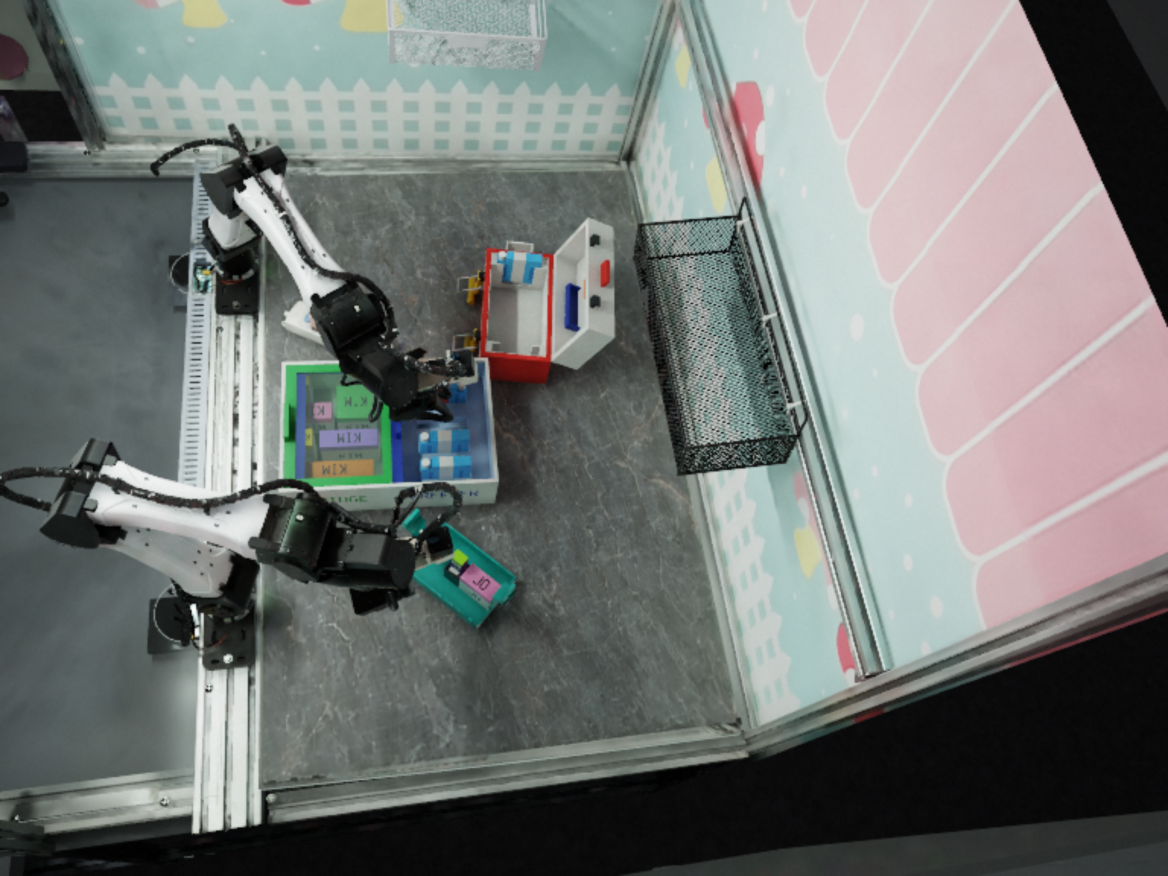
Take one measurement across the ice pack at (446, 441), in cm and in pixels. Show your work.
True size ≈ 8.0 cm
Edges: (419, 441), (469, 441)
Apparent size = 469 - 419 = 50 px
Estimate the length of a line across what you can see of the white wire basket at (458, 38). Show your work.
True size ≈ 25.7 cm
Edges: (388, 35), (547, 35)
Apparent size = 547 - 388 = 159 px
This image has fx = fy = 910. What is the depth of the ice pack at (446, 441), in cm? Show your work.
Distance = focal length × true size / apparent size = 910 × 8.0 / 50 = 145.6 cm
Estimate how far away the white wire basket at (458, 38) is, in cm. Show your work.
Distance = focal length × true size / apparent size = 910 × 25.7 / 159 = 147.1 cm
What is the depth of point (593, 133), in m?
1.88
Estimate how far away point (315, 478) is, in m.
1.38
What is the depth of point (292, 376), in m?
1.45
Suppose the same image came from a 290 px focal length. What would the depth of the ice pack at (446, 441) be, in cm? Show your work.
Distance = focal length × true size / apparent size = 290 × 8.0 / 50 = 46.4 cm
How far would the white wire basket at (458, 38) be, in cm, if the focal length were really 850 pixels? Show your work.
Distance = focal length × true size / apparent size = 850 × 25.7 / 159 = 137.4 cm
